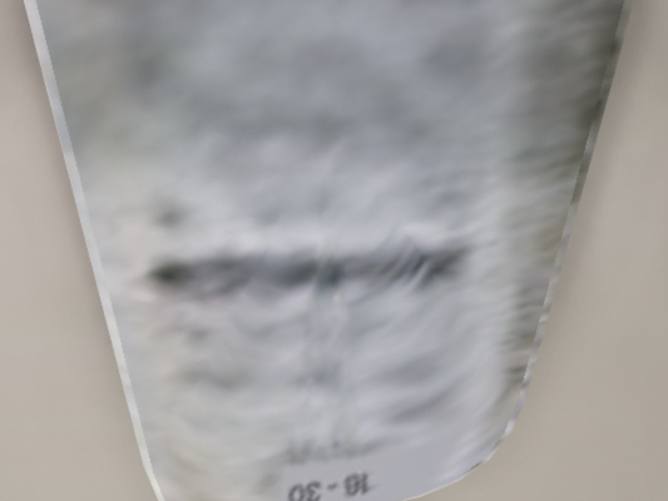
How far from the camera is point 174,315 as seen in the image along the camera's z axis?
10.8 cm

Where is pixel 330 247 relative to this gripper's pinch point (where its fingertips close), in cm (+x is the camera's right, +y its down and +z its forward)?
(0.1, 0.2, 1.8)

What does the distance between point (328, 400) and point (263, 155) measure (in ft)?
0.13

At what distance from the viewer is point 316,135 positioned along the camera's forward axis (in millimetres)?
92

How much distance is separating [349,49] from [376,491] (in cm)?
7.4

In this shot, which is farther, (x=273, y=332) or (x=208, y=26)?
(x=273, y=332)

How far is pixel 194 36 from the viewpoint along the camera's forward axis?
0.277 ft

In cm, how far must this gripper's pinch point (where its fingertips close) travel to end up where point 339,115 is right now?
1.4

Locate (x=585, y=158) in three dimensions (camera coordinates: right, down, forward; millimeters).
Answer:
(28, -10, 95)

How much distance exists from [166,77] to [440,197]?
0.109 ft

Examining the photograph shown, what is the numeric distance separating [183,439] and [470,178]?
5.8 centimetres

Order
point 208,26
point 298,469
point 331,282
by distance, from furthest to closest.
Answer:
point 298,469 → point 331,282 → point 208,26

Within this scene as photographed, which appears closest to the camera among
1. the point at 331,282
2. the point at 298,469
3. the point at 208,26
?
the point at 208,26

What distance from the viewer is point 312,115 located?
0.09m

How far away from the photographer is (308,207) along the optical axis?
0.10 meters

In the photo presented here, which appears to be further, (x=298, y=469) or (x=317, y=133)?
(x=298, y=469)

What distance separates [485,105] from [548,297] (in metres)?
0.03

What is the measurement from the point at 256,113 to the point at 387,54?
0.050 ft

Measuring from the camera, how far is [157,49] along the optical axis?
0.09m

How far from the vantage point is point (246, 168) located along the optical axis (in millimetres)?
94

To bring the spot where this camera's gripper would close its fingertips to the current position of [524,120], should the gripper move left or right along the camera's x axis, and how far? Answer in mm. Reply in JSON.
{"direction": "right", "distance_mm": 21}

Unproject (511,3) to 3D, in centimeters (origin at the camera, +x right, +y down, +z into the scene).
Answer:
(1.7, -2.4, 8.3)

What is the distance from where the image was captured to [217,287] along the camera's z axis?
0.345 feet

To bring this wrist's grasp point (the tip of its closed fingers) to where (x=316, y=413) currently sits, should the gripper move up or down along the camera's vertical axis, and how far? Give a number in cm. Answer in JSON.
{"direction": "down", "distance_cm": 2.5}

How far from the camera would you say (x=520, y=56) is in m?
0.09

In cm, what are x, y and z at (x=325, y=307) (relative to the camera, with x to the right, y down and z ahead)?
(-0.1, 0.7, 10.8)

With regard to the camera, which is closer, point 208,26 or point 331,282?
point 208,26
